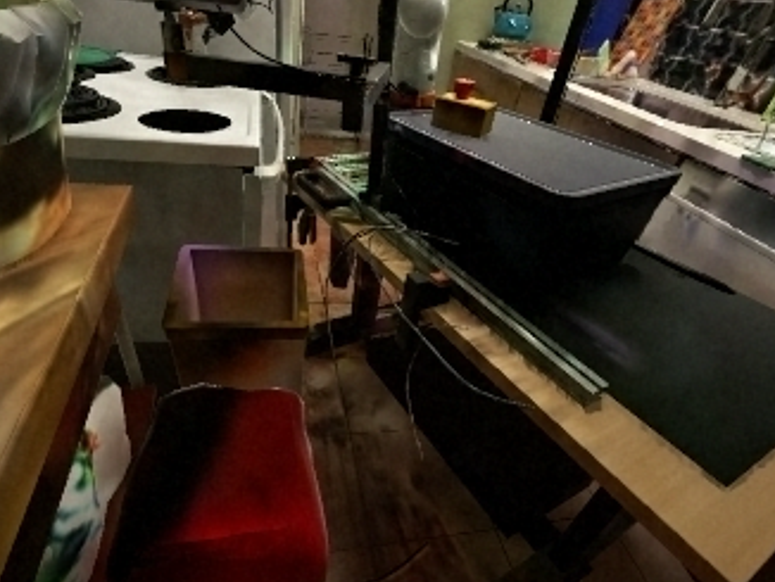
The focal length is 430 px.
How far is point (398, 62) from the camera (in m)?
1.052
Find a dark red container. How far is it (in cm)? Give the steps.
Pixel: (186, 538)
Opposite edges: (107, 564), (325, 577)
Size in the image = √((325 - 107)² + (577 - 564)²) = 218 px
Physical size ≈ 17.2 cm
Depth = focal length × physical size / size in the image = 430 × 17.2 / 218 = 33.9 cm
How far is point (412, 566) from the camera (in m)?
1.091
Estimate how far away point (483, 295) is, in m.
0.746
